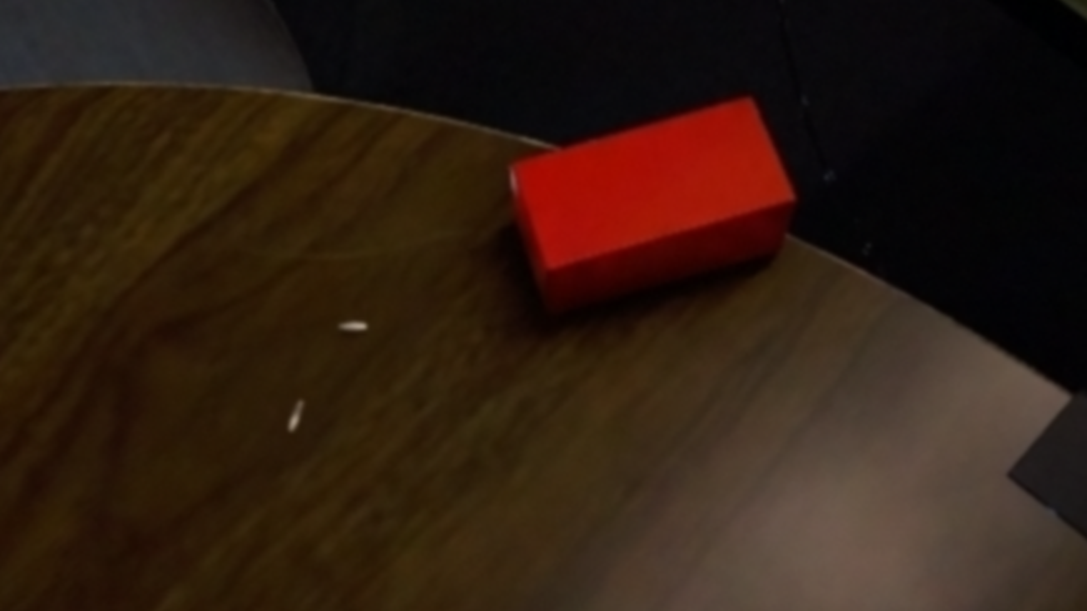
breadth of the red block at (649, 230) ... 3.9 cm
longest side of the red block at (649, 230) ... 6.1 cm
